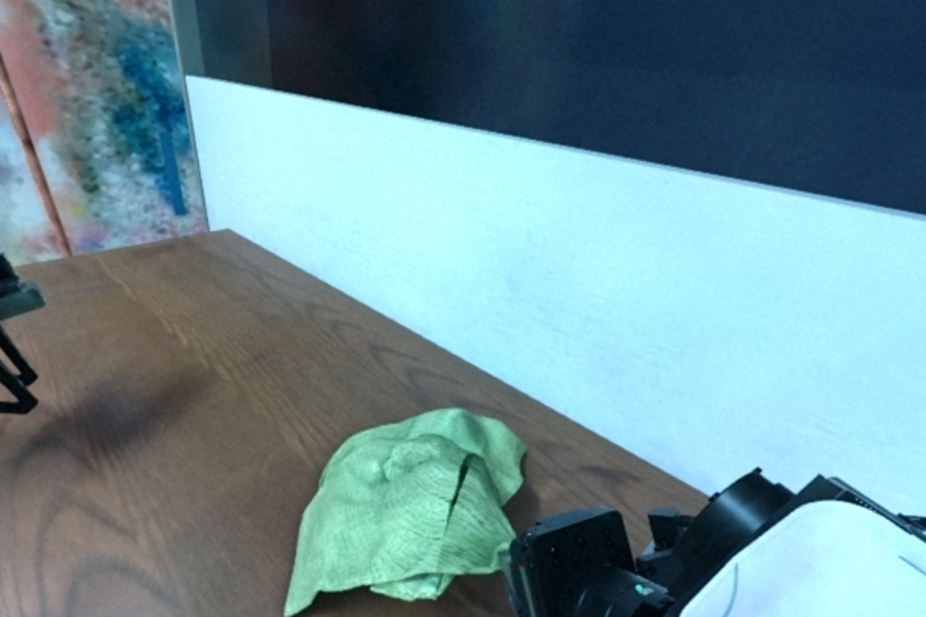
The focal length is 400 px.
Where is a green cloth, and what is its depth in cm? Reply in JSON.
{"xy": [402, 474], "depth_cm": 37.8}
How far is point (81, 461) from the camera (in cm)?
47.6
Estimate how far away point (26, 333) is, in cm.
66.6
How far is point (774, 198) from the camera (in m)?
0.402
